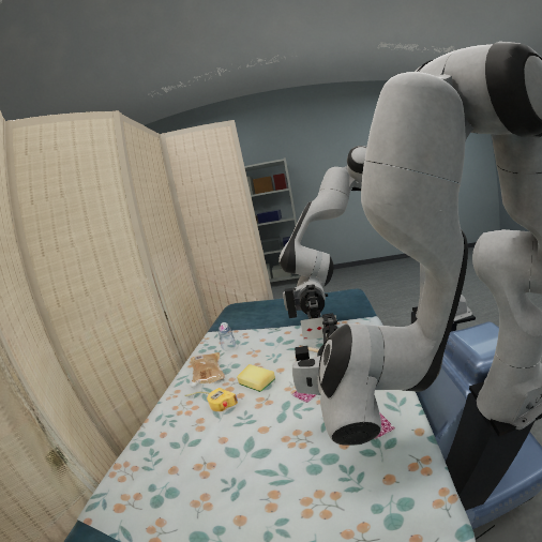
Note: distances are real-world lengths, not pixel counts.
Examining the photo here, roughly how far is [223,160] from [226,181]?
12.5 cm

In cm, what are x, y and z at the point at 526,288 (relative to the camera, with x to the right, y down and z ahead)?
(44.4, 3.0, 33.0)

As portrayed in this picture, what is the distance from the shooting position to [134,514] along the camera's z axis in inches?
13.08

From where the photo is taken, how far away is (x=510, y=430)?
0.341 m

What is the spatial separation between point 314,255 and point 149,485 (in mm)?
790

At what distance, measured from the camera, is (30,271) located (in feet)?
2.147

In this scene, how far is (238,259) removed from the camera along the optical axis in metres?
1.589

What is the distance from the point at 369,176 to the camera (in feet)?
0.834

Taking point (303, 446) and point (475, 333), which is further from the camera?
point (475, 333)

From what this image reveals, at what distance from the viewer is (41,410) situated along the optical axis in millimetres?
346

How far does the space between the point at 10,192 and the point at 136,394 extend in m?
0.897

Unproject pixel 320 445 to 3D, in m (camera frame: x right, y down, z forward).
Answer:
(0.104, 0.364, 0.489)

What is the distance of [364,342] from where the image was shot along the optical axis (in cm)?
33.3

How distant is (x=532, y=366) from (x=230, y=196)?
59.10 inches

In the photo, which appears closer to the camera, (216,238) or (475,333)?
(475,333)

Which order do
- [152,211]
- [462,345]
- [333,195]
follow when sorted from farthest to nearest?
[152,211] > [333,195] > [462,345]

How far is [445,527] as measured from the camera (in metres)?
0.229
